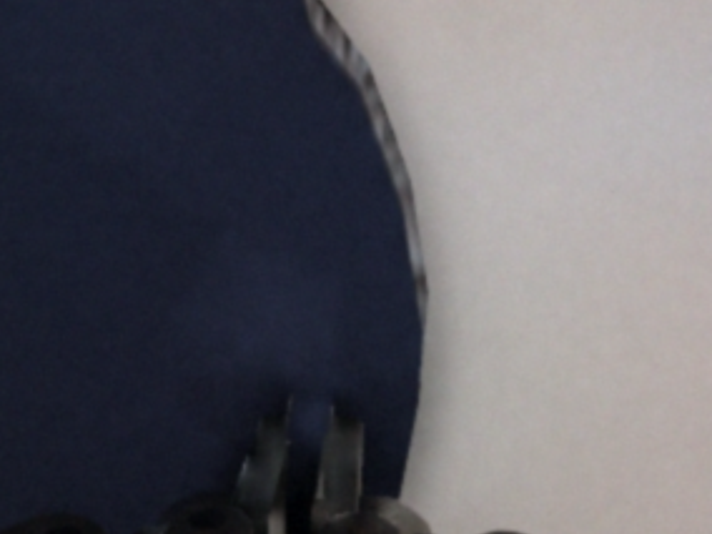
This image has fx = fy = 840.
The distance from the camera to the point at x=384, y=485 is 6.5 in.
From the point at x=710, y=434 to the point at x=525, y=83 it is 3.1 in.
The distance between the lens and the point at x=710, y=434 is 6.6 in.
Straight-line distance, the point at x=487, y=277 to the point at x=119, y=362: 2.8 in.
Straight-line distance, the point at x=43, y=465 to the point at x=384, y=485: 2.6 in.
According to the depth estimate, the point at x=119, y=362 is 6.4 in from the camera.
